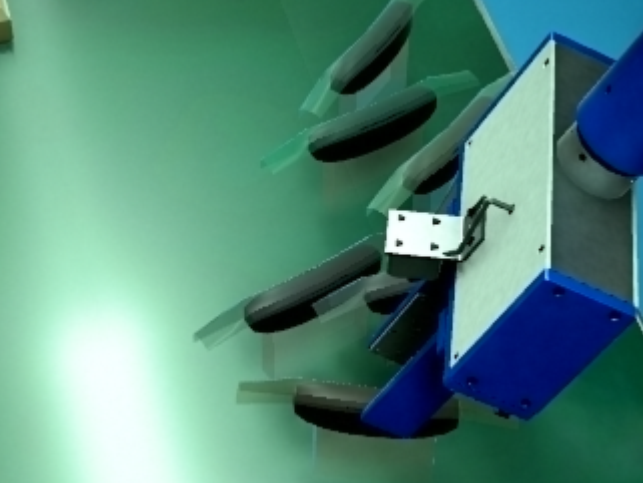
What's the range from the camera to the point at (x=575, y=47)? 85.1 centimetres
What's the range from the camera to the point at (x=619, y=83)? 75.8 centimetres
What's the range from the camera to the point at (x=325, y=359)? 103.5 centimetres
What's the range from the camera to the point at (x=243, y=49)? 121.4 centimetres
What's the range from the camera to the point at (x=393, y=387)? 88.3 centimetres
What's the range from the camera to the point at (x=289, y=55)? 121.0 centimetres
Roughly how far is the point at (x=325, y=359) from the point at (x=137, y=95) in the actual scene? 25.0 centimetres
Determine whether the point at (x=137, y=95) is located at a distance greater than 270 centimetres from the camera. no
